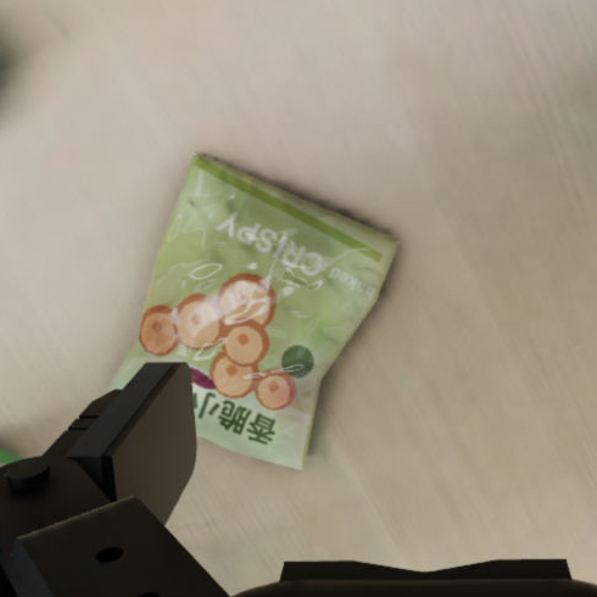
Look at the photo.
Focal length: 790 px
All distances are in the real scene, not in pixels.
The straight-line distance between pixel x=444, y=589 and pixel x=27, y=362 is 33.3 cm.
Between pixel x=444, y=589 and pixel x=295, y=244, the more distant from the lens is pixel x=295, y=244.
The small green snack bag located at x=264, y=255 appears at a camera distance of 32.7 cm.
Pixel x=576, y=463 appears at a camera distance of 36.0 cm.
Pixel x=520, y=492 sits 36.8 cm from the camera.
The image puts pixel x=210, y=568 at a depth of 40.6 cm.
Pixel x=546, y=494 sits 36.7 cm from the camera.
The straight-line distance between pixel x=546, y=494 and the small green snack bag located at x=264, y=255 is 17.4 cm.
